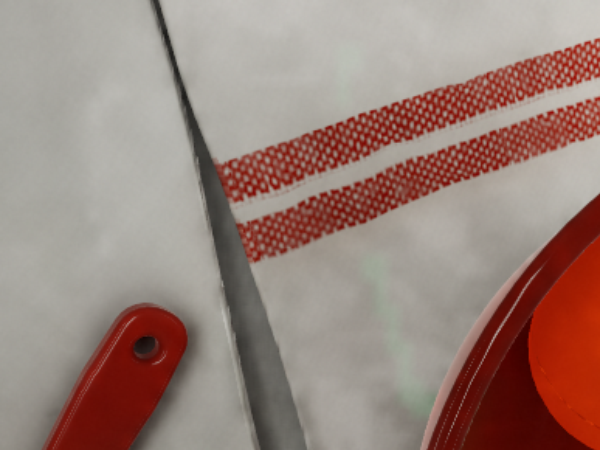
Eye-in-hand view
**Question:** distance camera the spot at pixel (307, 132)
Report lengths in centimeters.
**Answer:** Looks like 21.0 cm.

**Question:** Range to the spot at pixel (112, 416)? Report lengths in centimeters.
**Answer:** 19.8 cm or so.

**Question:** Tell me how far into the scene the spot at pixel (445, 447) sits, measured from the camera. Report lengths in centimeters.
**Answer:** 13.1 cm.

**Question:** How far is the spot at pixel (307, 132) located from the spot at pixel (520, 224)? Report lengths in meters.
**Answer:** Looks like 0.061 m.

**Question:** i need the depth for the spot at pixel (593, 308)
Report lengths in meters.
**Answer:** 0.154 m.

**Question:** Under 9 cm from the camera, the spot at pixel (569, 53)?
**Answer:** No

